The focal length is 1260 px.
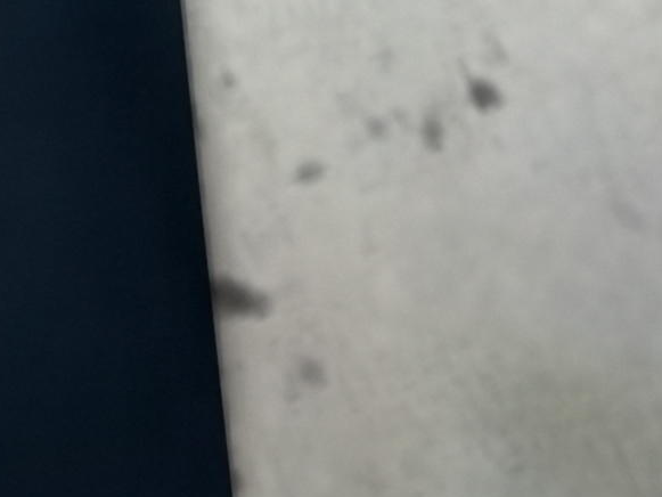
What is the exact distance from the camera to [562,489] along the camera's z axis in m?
0.11

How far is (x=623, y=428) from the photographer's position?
112mm

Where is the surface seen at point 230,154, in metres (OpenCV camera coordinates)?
(-0.009, -0.008, 0.113)

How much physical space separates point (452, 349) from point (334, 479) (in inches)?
0.61

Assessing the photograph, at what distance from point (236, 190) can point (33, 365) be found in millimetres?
24

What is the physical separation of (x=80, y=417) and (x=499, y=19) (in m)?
0.05

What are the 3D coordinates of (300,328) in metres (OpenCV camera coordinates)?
(-0.003, 0.007, 0.112)

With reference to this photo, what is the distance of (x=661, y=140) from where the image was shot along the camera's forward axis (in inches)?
4.51

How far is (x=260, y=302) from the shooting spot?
4.42 inches

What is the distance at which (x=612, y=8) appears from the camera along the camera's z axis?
11.6 cm

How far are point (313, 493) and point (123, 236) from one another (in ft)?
0.09

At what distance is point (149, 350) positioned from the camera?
110mm

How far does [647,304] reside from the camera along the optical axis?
4.46 inches

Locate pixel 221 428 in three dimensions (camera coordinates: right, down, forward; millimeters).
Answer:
(-10, 16, 110)

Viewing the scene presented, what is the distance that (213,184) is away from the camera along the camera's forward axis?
0.11 m

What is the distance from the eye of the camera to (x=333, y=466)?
0.365ft
